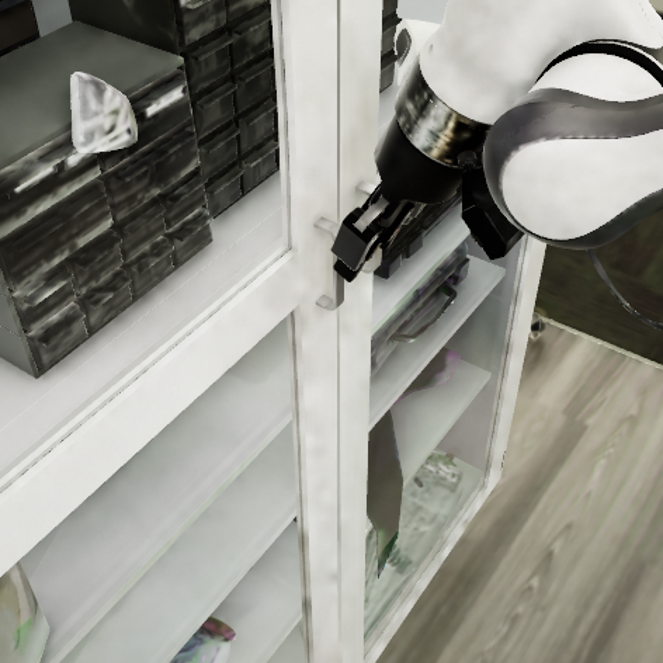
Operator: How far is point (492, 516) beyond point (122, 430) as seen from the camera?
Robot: 52.5 inches
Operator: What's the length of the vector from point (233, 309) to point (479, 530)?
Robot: 54.6 inches
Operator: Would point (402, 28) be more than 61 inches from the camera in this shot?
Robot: No
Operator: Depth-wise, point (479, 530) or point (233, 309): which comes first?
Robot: Point (233, 309)
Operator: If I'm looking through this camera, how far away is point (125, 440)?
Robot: 28.0 inches
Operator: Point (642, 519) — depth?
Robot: 79.9 inches
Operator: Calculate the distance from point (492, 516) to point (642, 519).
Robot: 13.2 inches
